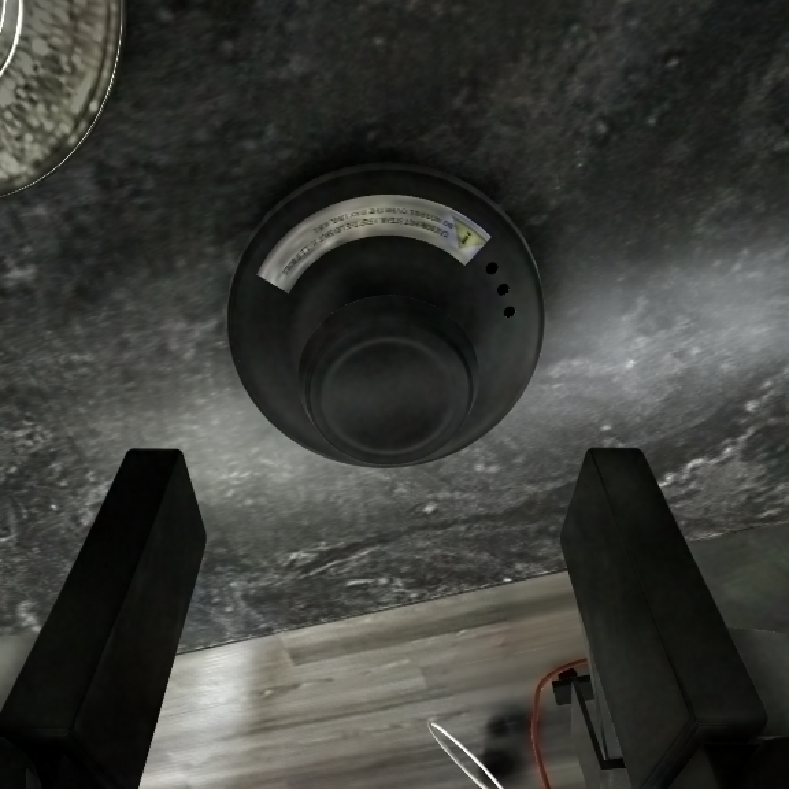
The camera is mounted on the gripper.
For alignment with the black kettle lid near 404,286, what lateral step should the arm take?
right by 0.5 centimeters

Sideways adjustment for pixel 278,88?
left by 2.4 centimeters

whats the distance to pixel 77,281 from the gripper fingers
11.3 centimeters

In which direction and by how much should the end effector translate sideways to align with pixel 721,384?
right by 9.9 centimeters

